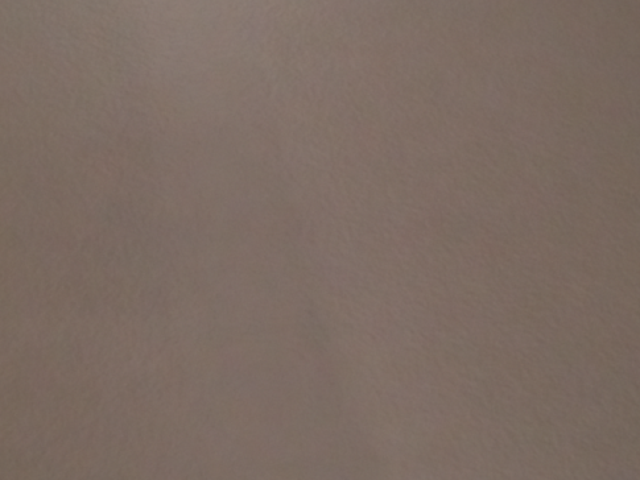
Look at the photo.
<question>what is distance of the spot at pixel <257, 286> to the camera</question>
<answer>about 9.7 in</answer>
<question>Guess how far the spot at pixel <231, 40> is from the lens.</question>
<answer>about 11.9 in</answer>
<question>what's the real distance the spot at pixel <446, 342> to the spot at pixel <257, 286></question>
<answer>about 1.5 in</answer>
